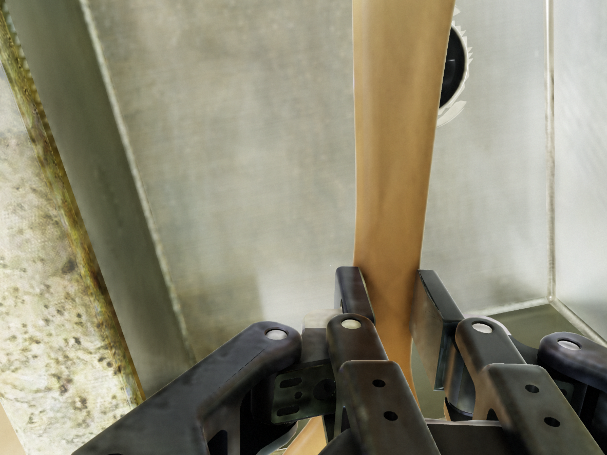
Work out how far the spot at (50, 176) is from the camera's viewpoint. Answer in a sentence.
The distance from the camera to the spot at (50, 176) is 30.6 centimetres.
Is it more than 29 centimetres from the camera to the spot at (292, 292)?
yes
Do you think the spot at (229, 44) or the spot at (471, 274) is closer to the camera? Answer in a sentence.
Of the spot at (229, 44) and the spot at (471, 274), the one in front from the camera's view is the spot at (229, 44).
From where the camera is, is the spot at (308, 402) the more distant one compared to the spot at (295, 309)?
no
